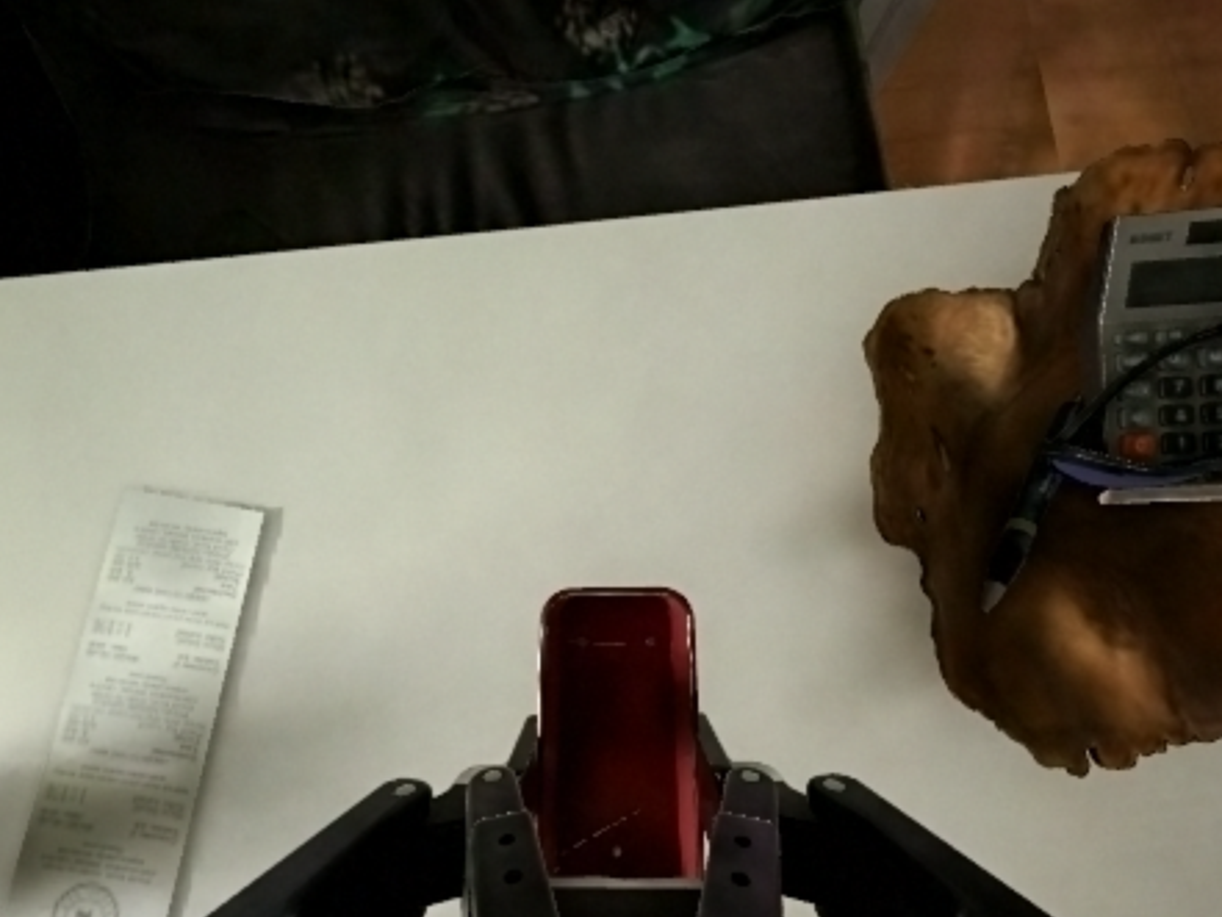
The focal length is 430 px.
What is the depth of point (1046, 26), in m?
1.140
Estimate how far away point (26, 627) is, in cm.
22.5
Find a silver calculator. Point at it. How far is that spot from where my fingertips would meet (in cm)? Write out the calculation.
Where the fingertips would meet: at (616, 741), depth ≈ 15.0 cm
Silver calculator: at (1159, 283), depth ≈ 21.2 cm
Ahead = object depth − fingertip depth = 21.2 − 15.0 = 6.2 cm
Right of the fingertips ≈ 26.8 cm
Down from the fingertips ≈ -18.6 cm
Straight-line distance = √(ahead² + right² + down²) = √(6.2² + 26.8² + (-18.6)²) = 33.2 cm
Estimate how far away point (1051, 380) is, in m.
0.236
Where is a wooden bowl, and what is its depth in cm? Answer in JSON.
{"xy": [1137, 627], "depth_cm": 19.2}
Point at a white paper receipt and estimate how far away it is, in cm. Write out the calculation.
Location: (117, 826)
Opposite edges: (53, 735), (199, 778)
Span in the image = √((199 − 53)² + (778 − 735)²) = 152 px
Real span ≈ 7.8 cm
Depth = focal length × real span / span in the image = 430 × 7.8 / 152 = 22.1 cm
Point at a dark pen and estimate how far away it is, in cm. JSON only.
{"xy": [1007, 547], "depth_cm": 20.6}
